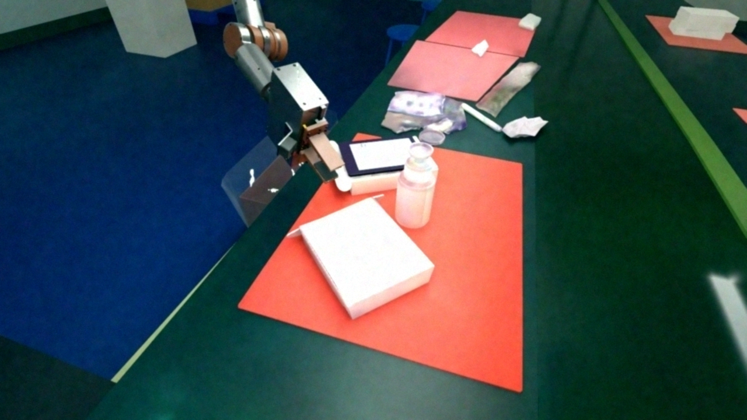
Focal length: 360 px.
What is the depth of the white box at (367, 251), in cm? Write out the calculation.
True size ≈ 13.7 cm
Edge pixels: (326, 280), (400, 228)
Apparent size = √((400 - 326)² + (280 - 228)²) = 90 px
Distance = focal length × true size / apparent size = 360 × 13.7 / 90 = 54.8 cm
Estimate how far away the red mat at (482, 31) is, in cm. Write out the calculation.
True size ≈ 37.5 cm
Edge pixels: (442, 25), (531, 39)
Apparent size = √((531 - 442)² + (39 - 25)²) = 90 px
Distance = focal length × true size / apparent size = 360 × 37.5 / 90 = 150.0 cm
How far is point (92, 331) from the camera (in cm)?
126.5
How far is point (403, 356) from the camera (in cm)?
44.1
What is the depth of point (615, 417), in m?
0.397
